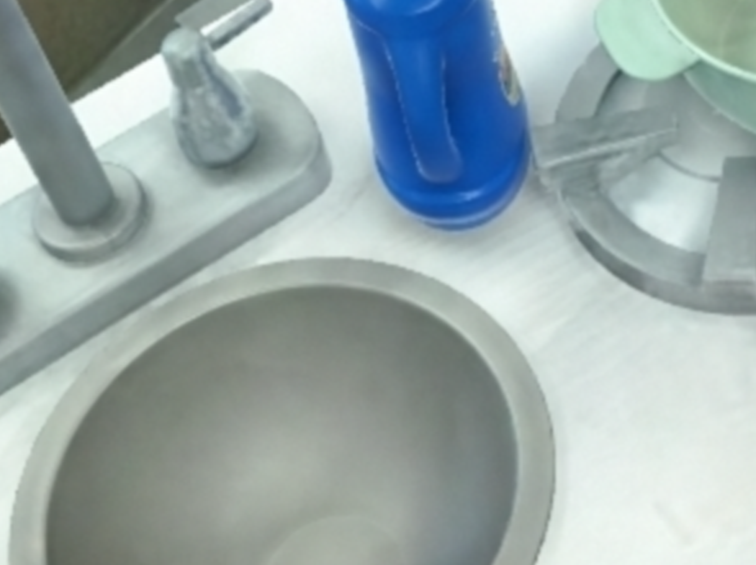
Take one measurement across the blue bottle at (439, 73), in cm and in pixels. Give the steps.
True size ≈ 4.7 cm
Endpoints: (365, 92), (509, 56)
Size in pixels = √((509 - 365)² + (92 - 56)²) = 148 px
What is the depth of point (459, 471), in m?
0.60
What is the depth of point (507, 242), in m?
0.60
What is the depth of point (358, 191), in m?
0.62
